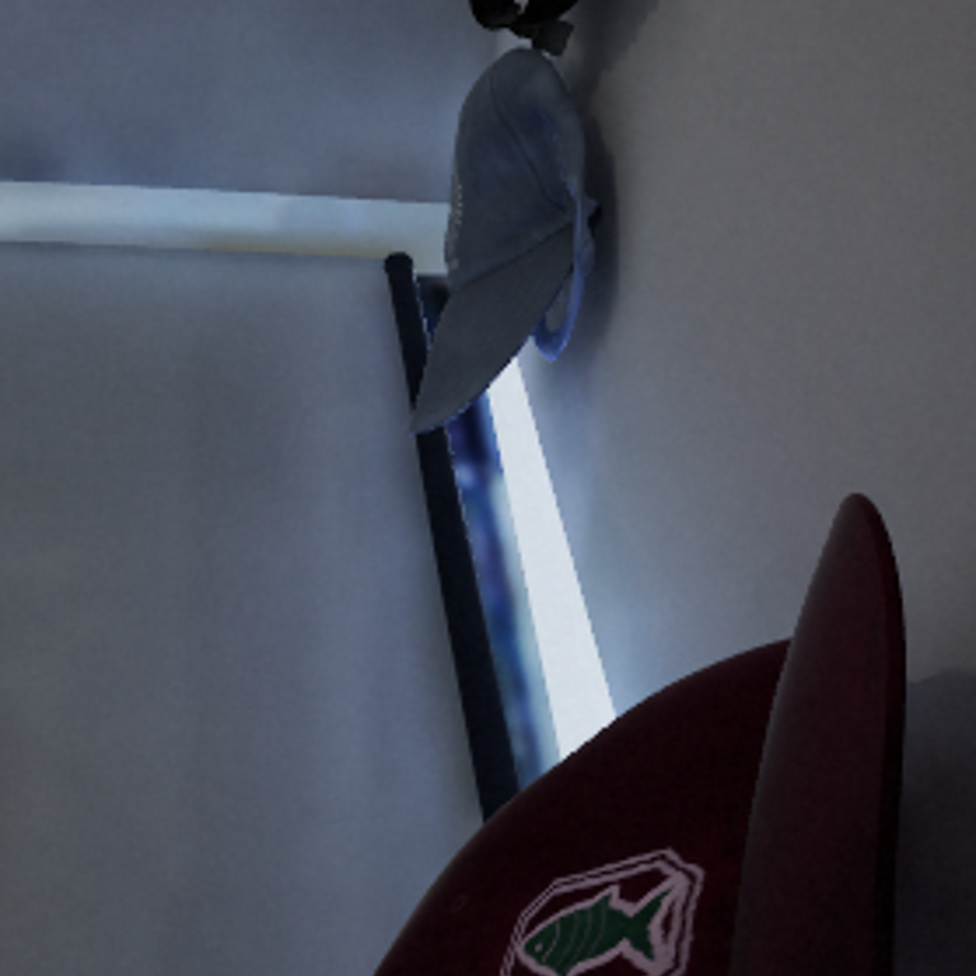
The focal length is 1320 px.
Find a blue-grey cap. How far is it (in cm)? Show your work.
Position in the image: (494, 190)
Endpoints: (494, 381), (548, 56)
Apparent span = √((548 - 494)² + (381 - 56)²) = 329 px
Physical span ≈ 15.4 cm
Depth = focal length · physical span / apparent span = 1320 · 15.4 / 329 = 61.8 cm
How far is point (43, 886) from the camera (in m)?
0.585
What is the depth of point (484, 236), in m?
0.683
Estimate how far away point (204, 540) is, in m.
0.764
